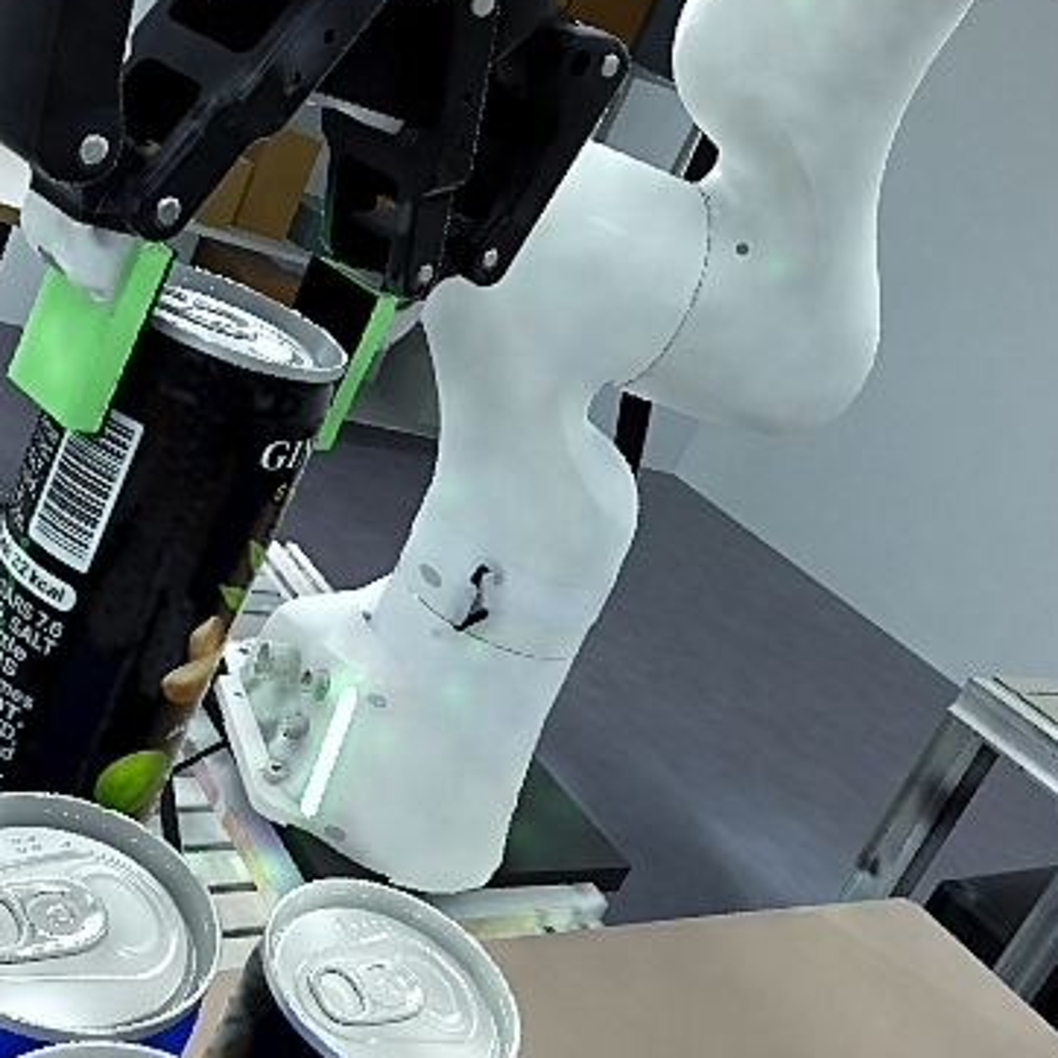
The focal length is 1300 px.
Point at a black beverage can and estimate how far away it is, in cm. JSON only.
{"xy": [112, 524], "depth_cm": 23.8}
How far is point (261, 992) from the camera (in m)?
0.233
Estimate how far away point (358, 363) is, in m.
0.271
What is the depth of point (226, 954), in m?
0.620
